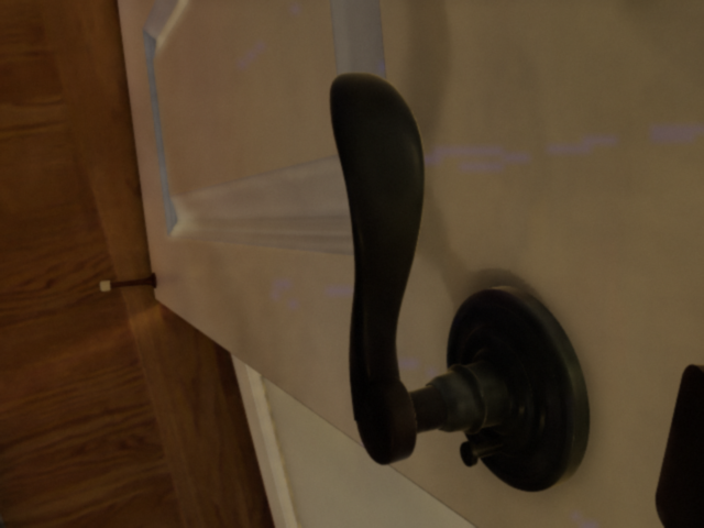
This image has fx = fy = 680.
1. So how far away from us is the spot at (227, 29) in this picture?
Roughly 47.9 cm
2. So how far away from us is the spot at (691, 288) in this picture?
Roughly 15.5 cm
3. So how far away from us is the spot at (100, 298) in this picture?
Roughly 102.6 cm
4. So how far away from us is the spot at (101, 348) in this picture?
Roughly 103.0 cm
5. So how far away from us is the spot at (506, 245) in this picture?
Roughly 21.6 cm
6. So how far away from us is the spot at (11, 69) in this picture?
Roughly 96.1 cm
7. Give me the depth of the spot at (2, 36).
Roughly 95.5 cm
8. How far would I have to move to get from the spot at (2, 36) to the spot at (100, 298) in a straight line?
Roughly 39.6 cm
